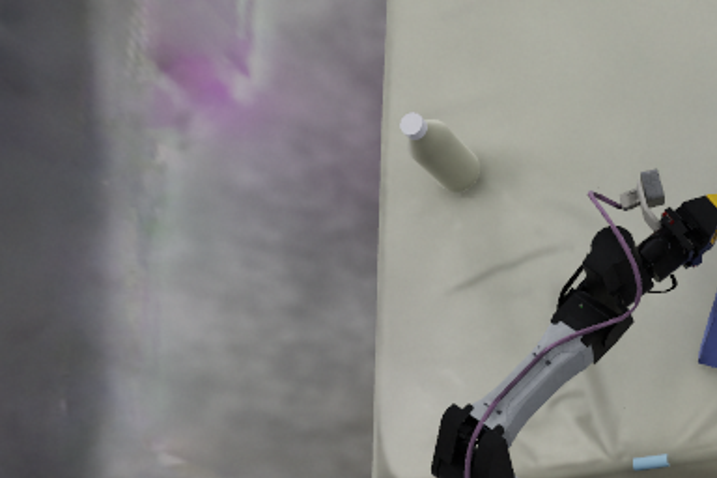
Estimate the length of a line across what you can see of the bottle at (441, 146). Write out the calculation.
True size: about 6.6 cm
Edges: (422, 166), (454, 134)
Apparent size = sqrt((454 - 422)^2 + (166 - 134)^2) = 45 px
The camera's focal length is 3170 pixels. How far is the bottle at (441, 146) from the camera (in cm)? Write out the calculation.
Depth = focal length * true size / apparent size = 3170 * 6.6 / 45 = 464.9 cm
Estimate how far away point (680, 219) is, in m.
4.141
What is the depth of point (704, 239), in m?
4.149
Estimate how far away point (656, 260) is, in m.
4.135
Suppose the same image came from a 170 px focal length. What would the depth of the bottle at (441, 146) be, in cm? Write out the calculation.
Depth = focal length * true size / apparent size = 170 * 6.6 / 45 = 24.9 cm
